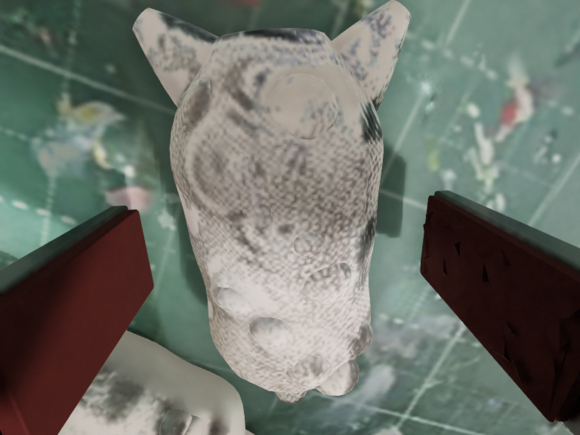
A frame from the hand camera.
How much distance separates the camera from the surface at x=111, y=188?
1. 1.7 inches
2. 0.9 inches
3. 3.4 inches
4. 6.5 inches
Answer: 3. 3.4 inches
How much distance separates the camera from the whitish plaster figurine at x=275, y=200?
1. 2.1 inches
2. 0.5 inches
3. 1.1 inches
4. 4.2 inches
Answer: 1. 2.1 inches
How much distance separates the camera from the surface at x=343, y=273?
1. 2.5 inches
2. 0.6 inches
3. 1.2 inches
4. 5.0 inches
Answer: 1. 2.5 inches
